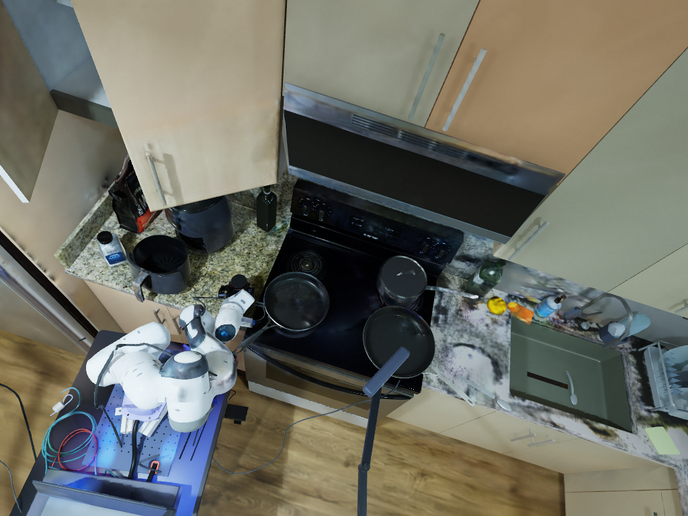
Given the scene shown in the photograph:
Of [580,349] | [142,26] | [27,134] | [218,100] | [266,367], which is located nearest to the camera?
[142,26]

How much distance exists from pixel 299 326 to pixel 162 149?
88.6cm

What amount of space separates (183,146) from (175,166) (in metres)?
0.07

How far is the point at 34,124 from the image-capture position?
1.19 m

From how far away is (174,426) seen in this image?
41.00 inches

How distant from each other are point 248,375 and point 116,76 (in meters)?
1.60

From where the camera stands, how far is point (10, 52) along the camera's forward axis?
1.08 metres

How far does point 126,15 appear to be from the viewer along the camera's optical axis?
0.75 m

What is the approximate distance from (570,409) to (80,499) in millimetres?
2056

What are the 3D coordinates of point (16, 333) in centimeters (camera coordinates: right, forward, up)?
(-186.1, 222.9, -42.9)

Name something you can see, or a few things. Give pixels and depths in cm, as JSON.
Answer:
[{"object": "dark pan", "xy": [379, 335], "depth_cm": 168.3}, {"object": "large black frying pan", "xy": [305, 304], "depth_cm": 169.8}, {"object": "green glass bottle", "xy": [480, 284], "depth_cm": 183.9}, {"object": "small white container", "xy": [113, 254], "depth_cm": 164.2}]

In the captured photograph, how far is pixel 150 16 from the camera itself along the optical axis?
2.511 feet

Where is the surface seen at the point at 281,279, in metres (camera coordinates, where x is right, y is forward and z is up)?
(-0.273, 1.723, -0.093)

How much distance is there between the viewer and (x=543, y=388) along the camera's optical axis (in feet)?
6.44

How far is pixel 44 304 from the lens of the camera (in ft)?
5.42

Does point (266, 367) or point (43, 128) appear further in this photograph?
point (266, 367)

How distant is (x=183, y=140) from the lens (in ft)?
3.40

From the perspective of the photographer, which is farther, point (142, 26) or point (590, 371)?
point (590, 371)
